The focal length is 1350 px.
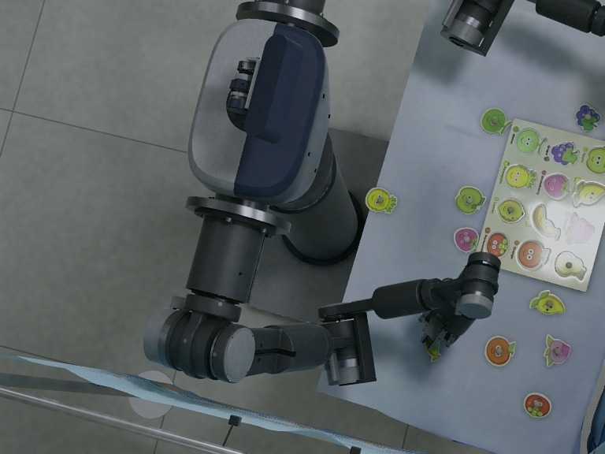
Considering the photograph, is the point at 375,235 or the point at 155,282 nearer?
the point at 375,235

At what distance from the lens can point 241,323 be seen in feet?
11.22

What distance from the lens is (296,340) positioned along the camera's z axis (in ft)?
7.39

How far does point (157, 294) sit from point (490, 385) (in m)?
1.12

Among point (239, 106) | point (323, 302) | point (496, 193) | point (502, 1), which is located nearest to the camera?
point (239, 106)

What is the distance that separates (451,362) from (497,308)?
0.454 feet

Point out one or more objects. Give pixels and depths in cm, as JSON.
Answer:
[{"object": "pale yellow puzzle board", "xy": [539, 154], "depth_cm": 266.3}]

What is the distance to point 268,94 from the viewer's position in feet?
6.41

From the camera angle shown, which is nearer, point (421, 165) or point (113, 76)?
point (421, 165)

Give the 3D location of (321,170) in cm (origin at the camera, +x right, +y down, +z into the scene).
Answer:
(3.6, -10.4, 249.8)

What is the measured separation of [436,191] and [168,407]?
3.533 feet

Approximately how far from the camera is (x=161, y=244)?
11.381ft

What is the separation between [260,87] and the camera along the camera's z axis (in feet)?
6.46

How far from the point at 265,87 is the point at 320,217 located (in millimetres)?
846

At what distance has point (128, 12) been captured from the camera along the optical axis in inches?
140.43

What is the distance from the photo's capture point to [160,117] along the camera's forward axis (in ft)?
11.54

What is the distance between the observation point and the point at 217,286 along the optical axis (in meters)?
2.14

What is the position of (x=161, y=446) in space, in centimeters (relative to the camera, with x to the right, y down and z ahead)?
(-35.4, 55.2, 339.5)
